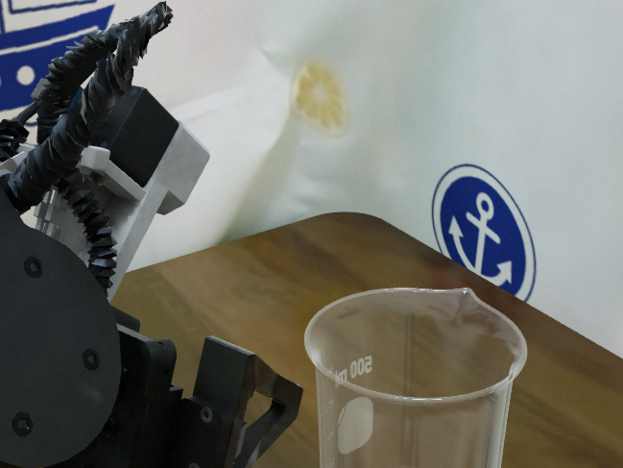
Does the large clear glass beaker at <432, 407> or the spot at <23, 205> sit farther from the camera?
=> The large clear glass beaker at <432, 407>
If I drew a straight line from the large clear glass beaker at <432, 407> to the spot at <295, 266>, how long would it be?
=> 14.3 in
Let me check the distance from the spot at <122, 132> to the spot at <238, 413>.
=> 4.1 in
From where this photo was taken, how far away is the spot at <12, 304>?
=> 7.7 in
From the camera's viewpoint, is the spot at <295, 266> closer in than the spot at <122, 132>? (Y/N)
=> N
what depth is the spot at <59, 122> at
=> 7.9 in
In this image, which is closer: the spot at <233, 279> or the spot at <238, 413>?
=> The spot at <238, 413>
